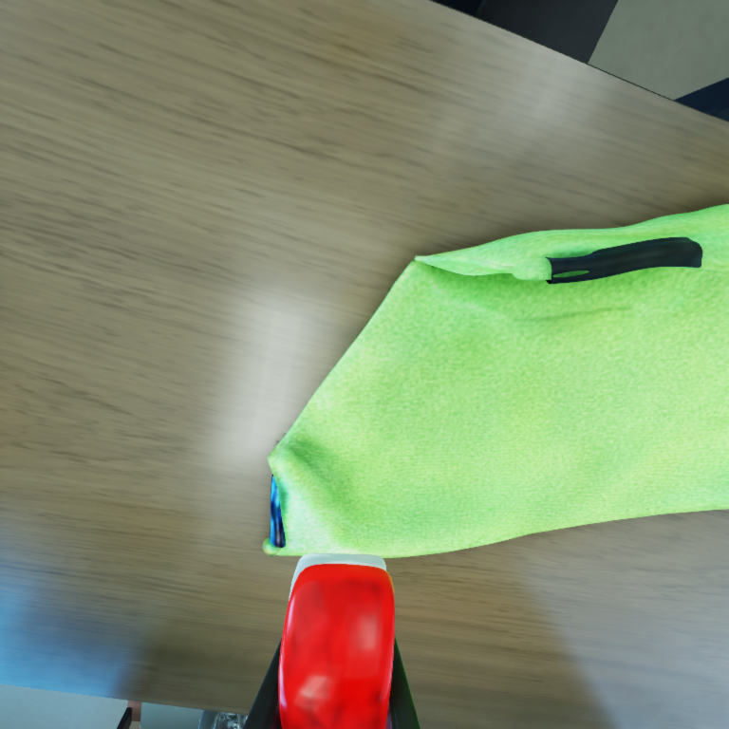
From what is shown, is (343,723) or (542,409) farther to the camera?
(542,409)

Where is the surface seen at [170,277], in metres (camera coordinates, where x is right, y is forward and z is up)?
(-0.078, 0.135, 0.035)

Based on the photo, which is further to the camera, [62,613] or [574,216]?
[62,613]

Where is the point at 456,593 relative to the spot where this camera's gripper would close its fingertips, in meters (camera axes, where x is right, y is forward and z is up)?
(0.064, 0.109, -0.059)

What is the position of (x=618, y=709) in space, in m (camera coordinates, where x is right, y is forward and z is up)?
(0.200, 0.263, -0.272)

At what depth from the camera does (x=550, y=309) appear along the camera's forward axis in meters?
0.139

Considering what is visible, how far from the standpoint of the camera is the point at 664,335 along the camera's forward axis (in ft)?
0.473

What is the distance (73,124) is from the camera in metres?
0.115

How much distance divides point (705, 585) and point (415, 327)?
0.255 metres

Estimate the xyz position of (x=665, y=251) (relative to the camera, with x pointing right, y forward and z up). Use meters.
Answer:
(0.095, 0.105, 0.036)

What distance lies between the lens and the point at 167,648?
0.227 m

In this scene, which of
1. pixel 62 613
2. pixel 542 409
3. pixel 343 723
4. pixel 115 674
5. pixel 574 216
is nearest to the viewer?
pixel 343 723

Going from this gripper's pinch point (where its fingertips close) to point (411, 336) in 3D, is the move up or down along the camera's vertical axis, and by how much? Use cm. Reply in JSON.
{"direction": "up", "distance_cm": 9.6}

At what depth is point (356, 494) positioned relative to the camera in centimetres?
17.4

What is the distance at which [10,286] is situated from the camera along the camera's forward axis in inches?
5.33

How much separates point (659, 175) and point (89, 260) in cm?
21.9

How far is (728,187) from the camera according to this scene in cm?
12.4

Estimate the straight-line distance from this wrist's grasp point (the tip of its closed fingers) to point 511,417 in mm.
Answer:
113

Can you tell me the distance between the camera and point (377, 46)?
0.108 meters

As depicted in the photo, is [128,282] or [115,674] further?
[115,674]

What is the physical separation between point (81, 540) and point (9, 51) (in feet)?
0.726

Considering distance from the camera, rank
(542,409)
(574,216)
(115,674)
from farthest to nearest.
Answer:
1. (115,674)
2. (542,409)
3. (574,216)

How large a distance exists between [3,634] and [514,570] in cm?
33.4

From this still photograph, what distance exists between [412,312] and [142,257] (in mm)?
110

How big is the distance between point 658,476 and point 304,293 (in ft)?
0.657

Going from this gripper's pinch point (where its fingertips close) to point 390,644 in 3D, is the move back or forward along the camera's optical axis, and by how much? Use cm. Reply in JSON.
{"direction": "back", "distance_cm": 2.1}

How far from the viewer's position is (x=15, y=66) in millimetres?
109
